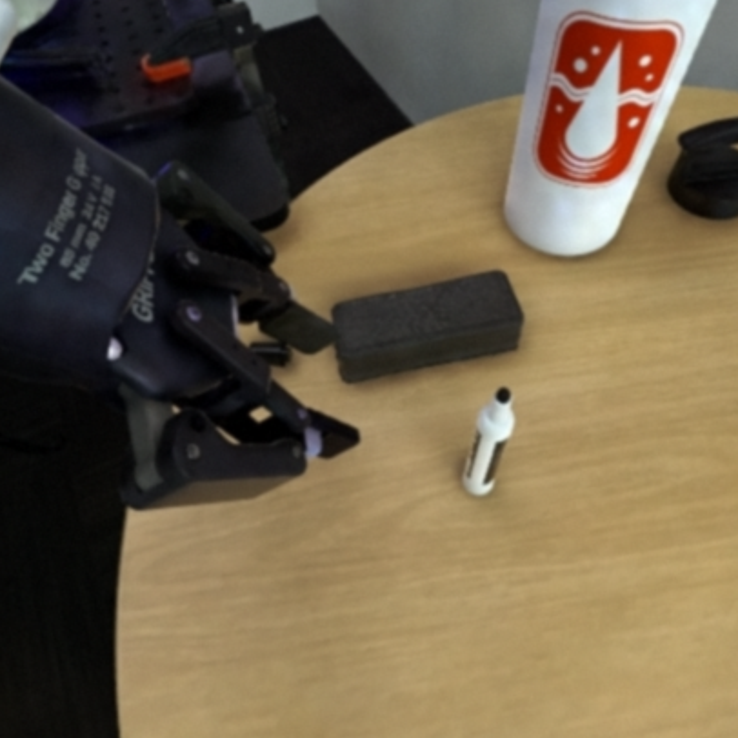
more distant: the white marker @ <480, 460> or the black flask lid @ <711, 171>	black flask lid
the black whiteboard eraser @ <400, 328> depth estimate (inches)	14.4
the spot at pixel <455, 8> compared to the spot at pixel <182, 373>, nearer	spot at pixel <182, 373>
distance from camera to the spot at pixel <726, 275> (inches)	16.0
